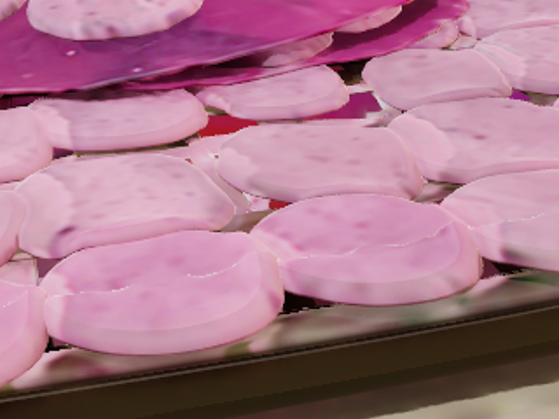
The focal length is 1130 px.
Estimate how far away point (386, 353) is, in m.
0.330
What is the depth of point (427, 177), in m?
0.412
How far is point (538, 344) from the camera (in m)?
0.343
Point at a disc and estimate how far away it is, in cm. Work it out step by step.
Location: (182, 269)
Endpoints: (43, 310), (282, 280)
Size in the image = sqrt((282 - 43)^2 + (310 - 280)^2) = 241 px
Real size: about 6.9 cm
Distance = focal length * real size / size in the image = 1130 * 6.9 / 241 = 32.4 cm
